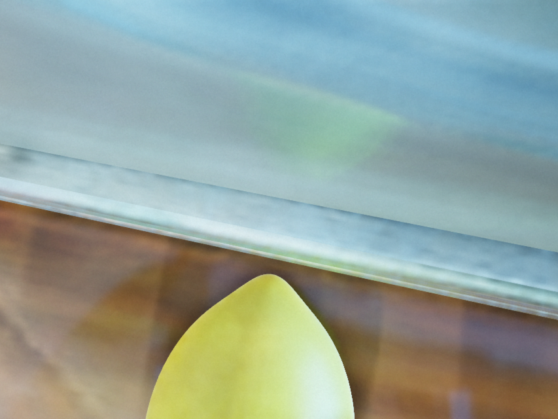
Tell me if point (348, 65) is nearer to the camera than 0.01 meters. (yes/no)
No.
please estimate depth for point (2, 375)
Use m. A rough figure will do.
0.12 meters.
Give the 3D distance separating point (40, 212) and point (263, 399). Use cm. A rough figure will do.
9 centimeters.
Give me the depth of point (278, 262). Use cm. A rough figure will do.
12 centimeters.
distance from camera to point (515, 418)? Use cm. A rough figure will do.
11 centimeters.
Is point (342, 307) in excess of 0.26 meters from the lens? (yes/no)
No.
